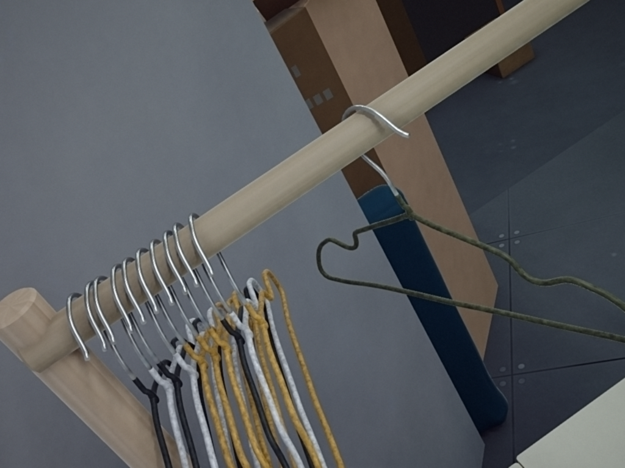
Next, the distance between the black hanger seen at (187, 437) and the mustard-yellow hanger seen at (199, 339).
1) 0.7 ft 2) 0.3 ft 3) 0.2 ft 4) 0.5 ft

3) 0.2 ft

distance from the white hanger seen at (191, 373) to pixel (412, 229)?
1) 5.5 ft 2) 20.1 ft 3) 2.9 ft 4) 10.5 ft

3) 2.9 ft

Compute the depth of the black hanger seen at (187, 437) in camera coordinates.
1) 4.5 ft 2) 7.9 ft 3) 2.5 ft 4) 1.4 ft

4) 1.4 ft

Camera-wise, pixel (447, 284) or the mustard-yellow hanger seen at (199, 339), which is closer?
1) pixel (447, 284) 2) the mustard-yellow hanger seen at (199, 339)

2) the mustard-yellow hanger seen at (199, 339)

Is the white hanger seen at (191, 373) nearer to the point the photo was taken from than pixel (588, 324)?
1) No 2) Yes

2) Yes

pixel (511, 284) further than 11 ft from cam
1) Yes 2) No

2) No

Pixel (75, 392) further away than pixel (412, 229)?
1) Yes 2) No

2) No

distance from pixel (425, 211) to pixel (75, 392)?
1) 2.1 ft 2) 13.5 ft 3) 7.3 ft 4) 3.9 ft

4) 3.9 ft

